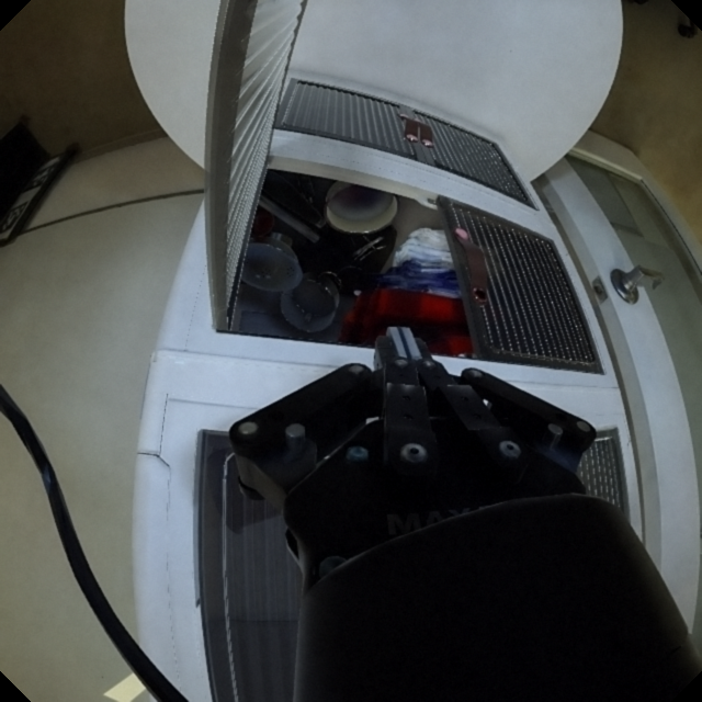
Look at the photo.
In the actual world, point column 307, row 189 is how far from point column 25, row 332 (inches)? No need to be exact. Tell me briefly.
I'd say 35 in.
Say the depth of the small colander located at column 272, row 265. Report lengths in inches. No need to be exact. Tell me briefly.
About 18 in.
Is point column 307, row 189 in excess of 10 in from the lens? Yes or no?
yes
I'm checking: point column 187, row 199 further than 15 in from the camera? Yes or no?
yes
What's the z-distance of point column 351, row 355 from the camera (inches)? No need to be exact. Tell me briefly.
Depth: 8 in.
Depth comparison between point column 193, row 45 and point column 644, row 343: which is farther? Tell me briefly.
Farther: point column 644, row 343
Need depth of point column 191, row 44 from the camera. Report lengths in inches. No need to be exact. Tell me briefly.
Approximately 13 in.
